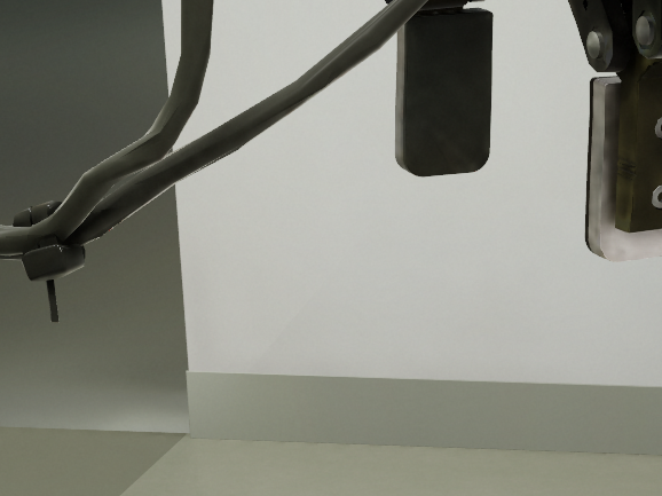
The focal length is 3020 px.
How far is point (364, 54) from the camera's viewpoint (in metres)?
0.521

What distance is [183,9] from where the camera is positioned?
517mm

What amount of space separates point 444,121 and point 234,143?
175 millimetres

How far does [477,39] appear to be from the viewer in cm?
69.7

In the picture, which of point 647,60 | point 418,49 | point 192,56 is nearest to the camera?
point 192,56

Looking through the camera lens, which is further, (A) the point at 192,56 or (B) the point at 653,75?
(B) the point at 653,75

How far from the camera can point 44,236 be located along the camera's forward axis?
0.540 metres

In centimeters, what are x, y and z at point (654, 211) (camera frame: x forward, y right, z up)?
(60.9, 6.5, 0.7)

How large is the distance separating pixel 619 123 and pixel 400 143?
97 mm

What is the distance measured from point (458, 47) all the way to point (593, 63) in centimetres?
9.3

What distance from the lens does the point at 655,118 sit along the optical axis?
605mm

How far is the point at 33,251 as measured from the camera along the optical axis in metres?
0.542

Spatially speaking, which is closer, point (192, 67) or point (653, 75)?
point (192, 67)

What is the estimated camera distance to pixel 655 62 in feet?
1.949

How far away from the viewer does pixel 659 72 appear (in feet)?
1.969

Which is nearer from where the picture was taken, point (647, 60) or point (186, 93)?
point (186, 93)

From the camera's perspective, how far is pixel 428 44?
0.692m

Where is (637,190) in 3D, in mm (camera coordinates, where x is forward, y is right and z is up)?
(607, 62, 12)

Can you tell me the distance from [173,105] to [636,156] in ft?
0.405

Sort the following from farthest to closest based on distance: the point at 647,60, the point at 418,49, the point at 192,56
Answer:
the point at 418,49
the point at 647,60
the point at 192,56

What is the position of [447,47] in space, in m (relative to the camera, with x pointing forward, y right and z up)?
(0.694, 0.027, 0.046)

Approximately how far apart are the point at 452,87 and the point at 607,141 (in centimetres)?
9.3

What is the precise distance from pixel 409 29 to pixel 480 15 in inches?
0.71
